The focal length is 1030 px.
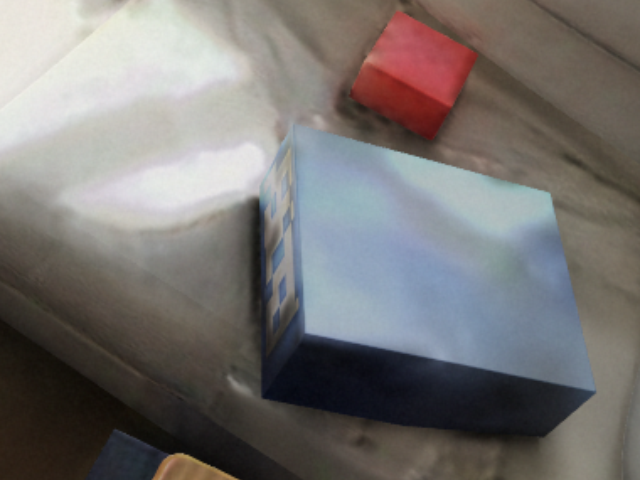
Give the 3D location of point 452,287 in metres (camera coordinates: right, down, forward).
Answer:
(0.130, 0.046, 0.997)

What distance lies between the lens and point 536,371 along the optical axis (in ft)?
3.19

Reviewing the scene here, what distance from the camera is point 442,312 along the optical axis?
0.97 m

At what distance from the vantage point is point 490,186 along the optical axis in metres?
1.10

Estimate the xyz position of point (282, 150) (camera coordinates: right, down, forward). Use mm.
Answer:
(-38, -93, 1070)

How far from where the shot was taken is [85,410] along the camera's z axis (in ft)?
4.32

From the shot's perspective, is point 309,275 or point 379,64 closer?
point 309,275

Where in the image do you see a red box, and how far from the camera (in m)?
[418,56], 1.221 m

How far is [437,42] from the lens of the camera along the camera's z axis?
4.080 ft

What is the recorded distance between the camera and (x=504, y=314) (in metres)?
1.00

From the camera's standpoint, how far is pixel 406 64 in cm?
120.7

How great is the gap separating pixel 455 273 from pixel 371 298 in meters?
0.10

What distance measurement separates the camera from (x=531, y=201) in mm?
1108

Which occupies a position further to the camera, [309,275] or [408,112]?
[408,112]

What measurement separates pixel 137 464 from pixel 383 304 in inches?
10.20

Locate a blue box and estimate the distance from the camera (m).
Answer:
(368, 290), 0.959 m

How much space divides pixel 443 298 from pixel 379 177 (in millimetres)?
148

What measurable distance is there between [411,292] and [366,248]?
6.1cm
